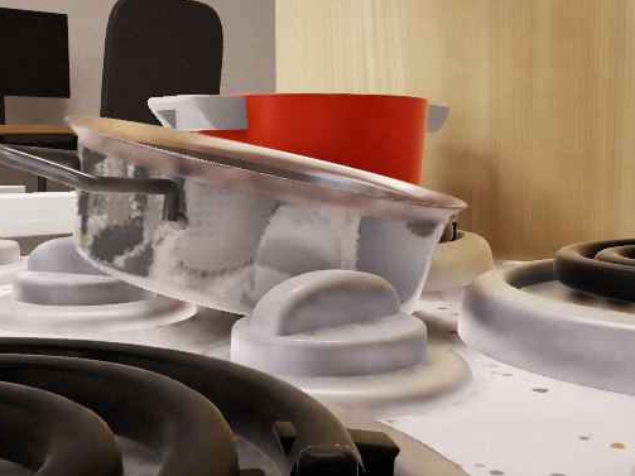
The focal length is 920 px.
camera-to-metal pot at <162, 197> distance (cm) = 18.9
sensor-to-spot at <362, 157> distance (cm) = 30.0
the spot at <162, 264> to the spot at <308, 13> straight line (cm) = 27.9
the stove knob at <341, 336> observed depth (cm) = 16.1
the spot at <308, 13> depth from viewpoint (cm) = 44.6
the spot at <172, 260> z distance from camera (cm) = 19.1
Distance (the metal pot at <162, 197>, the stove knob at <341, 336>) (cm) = 5.2
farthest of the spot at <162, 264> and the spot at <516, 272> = spot at <516, 272>
